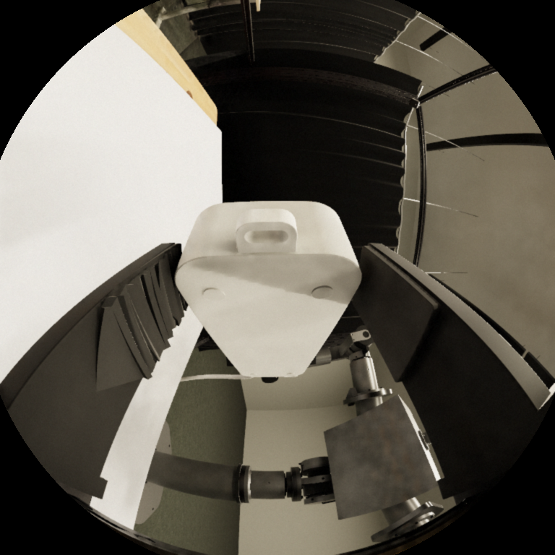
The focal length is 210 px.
[request] How far into the scene is the white power strip at pixel (245, 274), counting from the camera? [inches]
[reply] Roughly 2.6 inches.
[request] Compute the norm of the vector from the point at (77, 277) to the white power strip at pixel (245, 274). [inches]
[reply] Roughly 6.4 inches.
[request] camera to the point at (273, 141) longer than camera to the point at (178, 487)? (Y/N)
[reply] Y.
[request] Quick one: the point at (77, 277) nearer the lens than the point at (178, 166)? (Y/N)
[reply] Y.
[request] Please tell me the depth of the point at (248, 366) as seen from the camera. [inches]
[reply] Roughly 6.8 inches.
